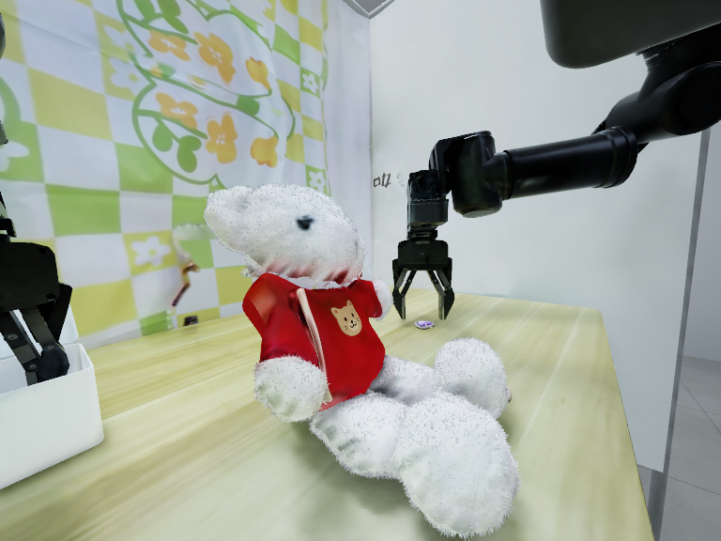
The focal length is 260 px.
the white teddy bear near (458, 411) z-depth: 0.14 m.
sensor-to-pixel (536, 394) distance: 0.24 m.
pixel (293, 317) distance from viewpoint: 0.16 m.
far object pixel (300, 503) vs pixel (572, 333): Pixel (572, 333).
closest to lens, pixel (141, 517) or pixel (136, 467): Pixel (141, 517).
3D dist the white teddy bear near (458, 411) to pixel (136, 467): 0.22 m.
